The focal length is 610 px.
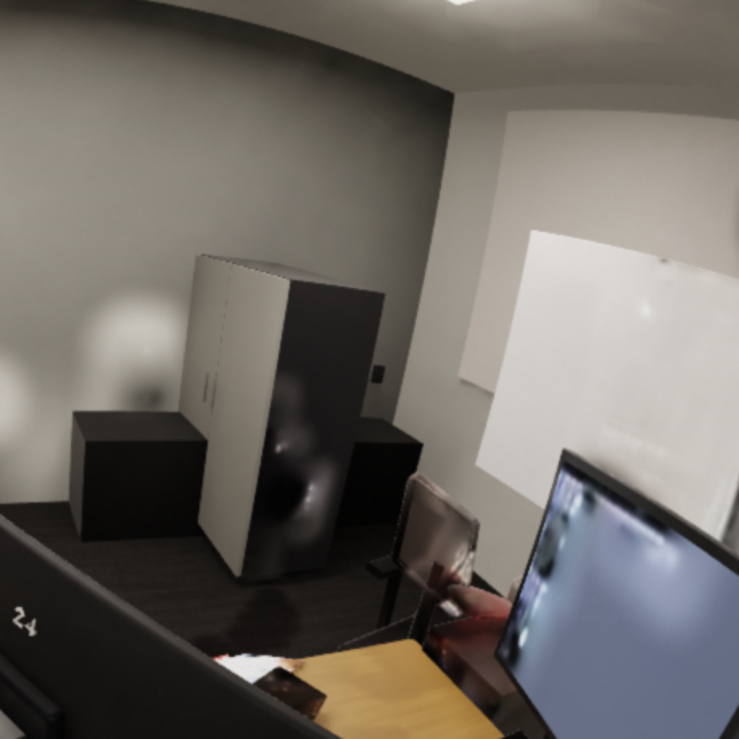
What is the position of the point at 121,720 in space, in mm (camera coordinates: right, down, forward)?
(-155, 227, 323)

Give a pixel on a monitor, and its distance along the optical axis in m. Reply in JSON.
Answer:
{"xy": [53, 702], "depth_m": 0.349}

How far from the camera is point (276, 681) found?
0.92 m

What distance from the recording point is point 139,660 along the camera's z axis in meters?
0.33

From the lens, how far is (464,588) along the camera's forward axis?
1352 mm

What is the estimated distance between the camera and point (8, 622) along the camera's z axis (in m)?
0.37

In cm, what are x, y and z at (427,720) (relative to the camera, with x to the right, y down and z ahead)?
(13.3, 61.5, 96.9)

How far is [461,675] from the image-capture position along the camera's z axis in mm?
1084

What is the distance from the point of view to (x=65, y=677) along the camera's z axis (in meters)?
0.34

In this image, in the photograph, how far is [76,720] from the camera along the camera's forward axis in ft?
1.11

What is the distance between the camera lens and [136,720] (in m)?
0.32
